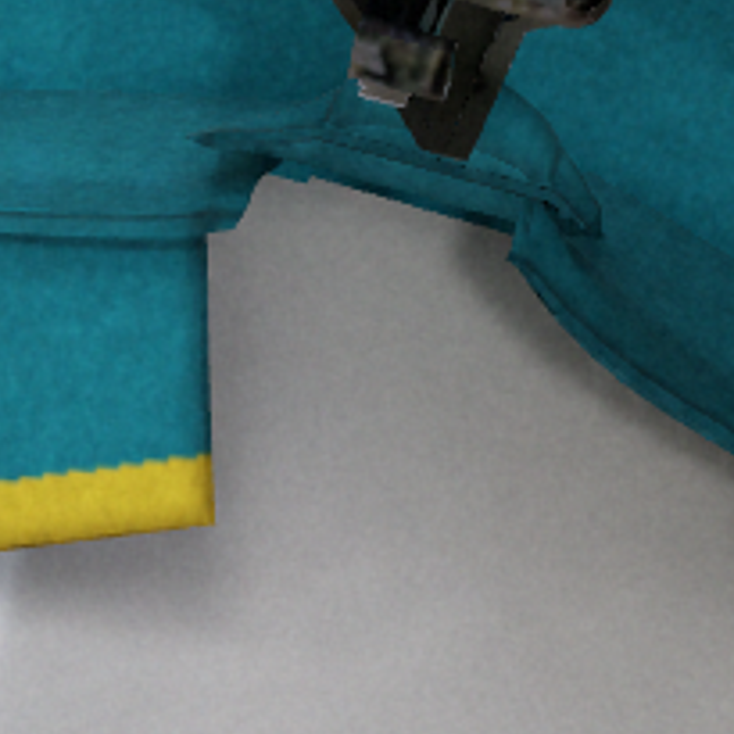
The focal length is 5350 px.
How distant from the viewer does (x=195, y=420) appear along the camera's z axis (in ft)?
3.48

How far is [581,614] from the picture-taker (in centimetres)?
108.3

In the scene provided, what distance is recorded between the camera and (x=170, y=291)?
1056 millimetres

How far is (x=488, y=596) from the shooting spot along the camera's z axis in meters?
1.08

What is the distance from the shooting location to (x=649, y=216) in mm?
1115

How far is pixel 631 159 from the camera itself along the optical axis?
1.13m

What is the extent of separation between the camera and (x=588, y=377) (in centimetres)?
111.2

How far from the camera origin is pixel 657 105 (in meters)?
1.14

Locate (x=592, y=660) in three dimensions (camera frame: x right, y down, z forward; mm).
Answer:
(45, 59, 1077)

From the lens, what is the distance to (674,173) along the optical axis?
44.50 inches

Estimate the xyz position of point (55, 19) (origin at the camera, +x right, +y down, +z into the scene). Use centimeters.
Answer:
(-6.7, -7.4, 114.6)
